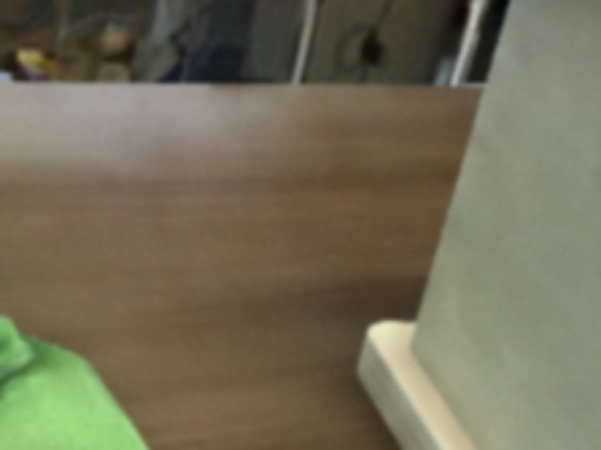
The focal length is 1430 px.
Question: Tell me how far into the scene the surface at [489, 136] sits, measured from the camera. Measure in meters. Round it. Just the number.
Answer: 0.25

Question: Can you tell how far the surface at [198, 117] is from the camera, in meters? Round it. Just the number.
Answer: 0.40

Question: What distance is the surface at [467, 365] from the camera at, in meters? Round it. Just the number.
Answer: 0.25

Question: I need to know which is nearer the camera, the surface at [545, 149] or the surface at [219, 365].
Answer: surface at [545, 149]

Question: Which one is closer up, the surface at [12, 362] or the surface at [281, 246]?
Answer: surface at [12, 362]

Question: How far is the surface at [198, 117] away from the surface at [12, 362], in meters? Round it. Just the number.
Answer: 0.17

